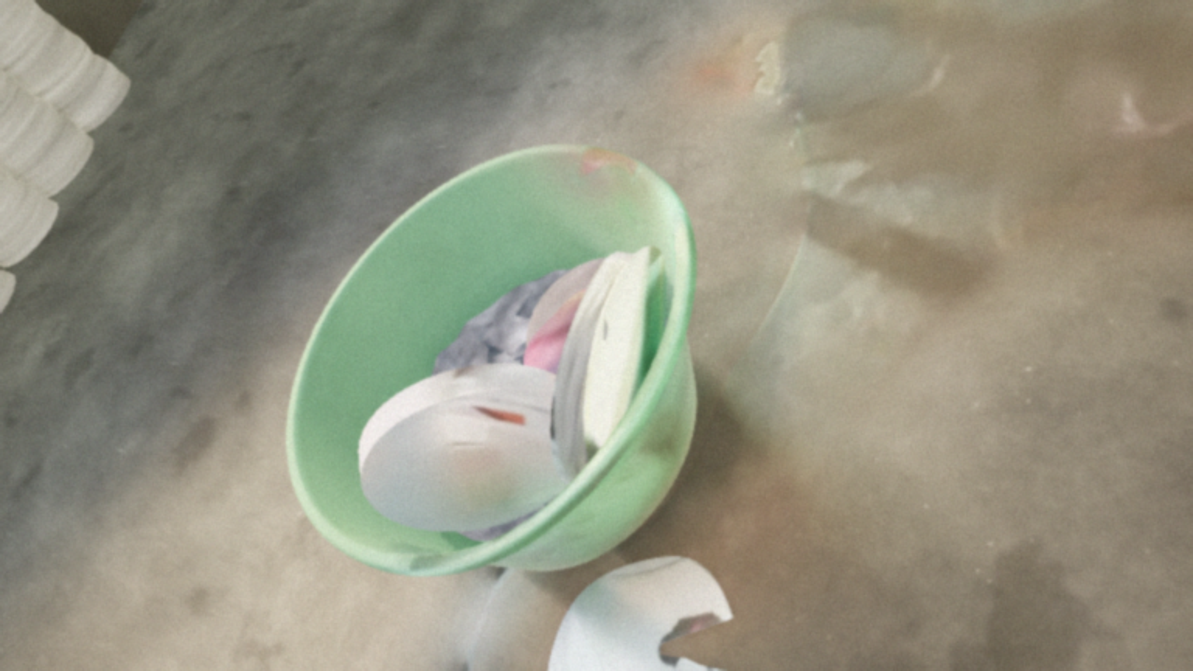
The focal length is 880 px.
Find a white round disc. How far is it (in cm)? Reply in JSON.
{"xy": [445, 443], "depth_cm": 73.5}
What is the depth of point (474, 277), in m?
1.020
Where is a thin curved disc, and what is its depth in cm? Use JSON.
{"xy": [567, 373], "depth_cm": 66.0}
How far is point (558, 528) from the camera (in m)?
0.732
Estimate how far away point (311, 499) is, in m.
0.789
